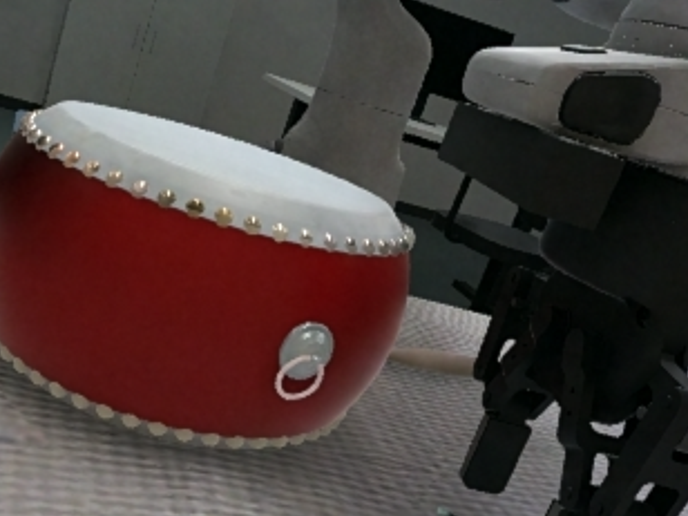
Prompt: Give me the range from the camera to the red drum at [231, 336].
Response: 14.2 in.

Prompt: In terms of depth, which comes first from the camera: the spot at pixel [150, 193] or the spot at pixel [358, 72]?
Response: The spot at pixel [150, 193].

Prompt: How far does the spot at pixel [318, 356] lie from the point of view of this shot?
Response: 14.8 in.

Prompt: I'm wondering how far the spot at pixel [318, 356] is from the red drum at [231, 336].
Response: 1.6 in.

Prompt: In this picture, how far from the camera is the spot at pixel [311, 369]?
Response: 15.0 in.

